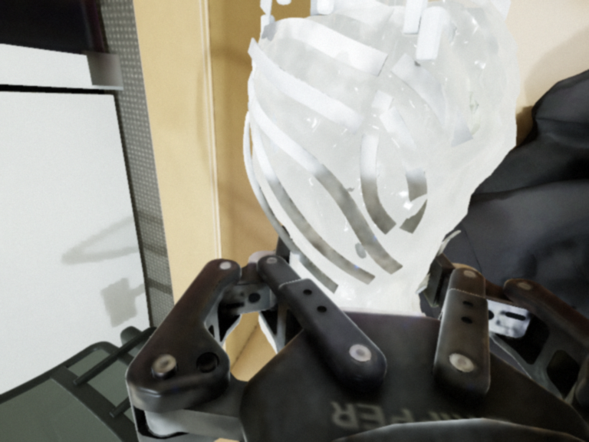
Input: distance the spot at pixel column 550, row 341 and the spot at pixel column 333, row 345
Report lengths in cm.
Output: Looks like 8.0 cm.
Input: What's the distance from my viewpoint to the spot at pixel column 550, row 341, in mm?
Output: The depth is 97 mm.
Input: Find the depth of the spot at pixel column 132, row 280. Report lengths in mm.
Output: I'd estimate 1708 mm.
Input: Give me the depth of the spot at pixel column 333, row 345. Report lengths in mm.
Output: It's 75 mm away.
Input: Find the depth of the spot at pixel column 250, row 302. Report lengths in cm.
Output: Roughly 11.9 cm.
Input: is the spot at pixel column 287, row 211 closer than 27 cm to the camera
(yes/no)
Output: yes
